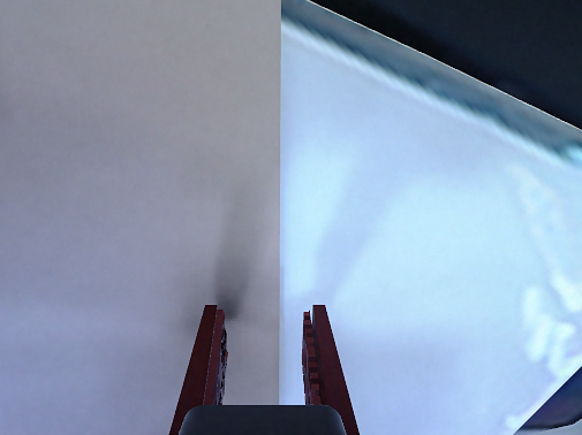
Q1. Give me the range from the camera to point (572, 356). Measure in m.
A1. Roughly 0.182 m from the viewpoint.

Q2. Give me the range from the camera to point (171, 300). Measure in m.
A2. Roughly 0.167 m from the viewpoint.

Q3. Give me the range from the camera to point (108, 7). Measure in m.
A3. Roughly 0.126 m from the viewpoint.

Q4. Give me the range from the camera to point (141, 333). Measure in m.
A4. Roughly 0.173 m from the viewpoint.

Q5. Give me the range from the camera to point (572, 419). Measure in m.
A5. Roughly 0.205 m from the viewpoint.

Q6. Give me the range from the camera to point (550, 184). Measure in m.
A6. Roughly 0.152 m from the viewpoint.

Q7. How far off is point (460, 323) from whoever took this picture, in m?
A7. Estimated at 0.178 m.

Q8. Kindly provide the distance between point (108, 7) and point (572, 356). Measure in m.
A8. Somewhere around 0.185 m.

